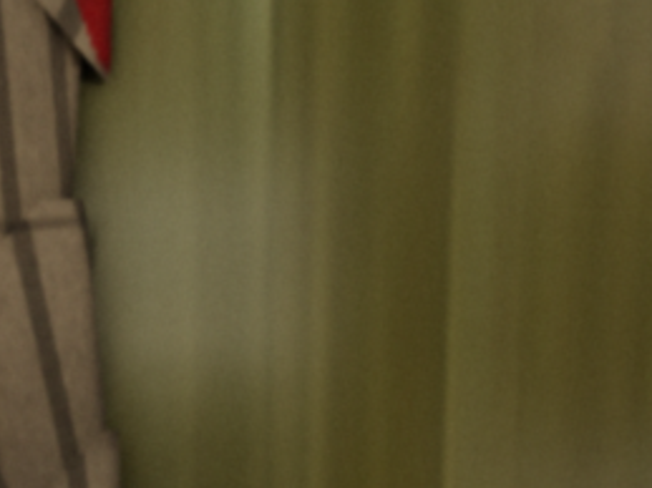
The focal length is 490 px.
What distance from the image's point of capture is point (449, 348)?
0.581 feet

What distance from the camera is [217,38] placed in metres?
0.17

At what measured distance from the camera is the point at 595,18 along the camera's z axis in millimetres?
213

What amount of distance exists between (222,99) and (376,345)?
0.09 meters

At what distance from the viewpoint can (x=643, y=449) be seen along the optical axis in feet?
0.63

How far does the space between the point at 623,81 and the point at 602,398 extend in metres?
0.10

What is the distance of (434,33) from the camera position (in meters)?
0.20

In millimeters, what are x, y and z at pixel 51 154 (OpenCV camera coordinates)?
(-76, -25, 131)

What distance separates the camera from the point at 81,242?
133 mm

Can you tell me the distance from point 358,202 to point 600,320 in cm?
8.8

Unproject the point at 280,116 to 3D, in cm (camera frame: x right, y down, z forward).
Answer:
(-1.8, -3.7, 17.5)

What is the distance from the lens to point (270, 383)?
0.510 ft

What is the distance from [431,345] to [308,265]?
0.05 m

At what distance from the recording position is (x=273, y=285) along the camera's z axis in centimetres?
16.2

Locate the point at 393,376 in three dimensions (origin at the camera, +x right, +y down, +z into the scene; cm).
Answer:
(2.0, 4.5, 16.9)

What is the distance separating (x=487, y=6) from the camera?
20.3 centimetres
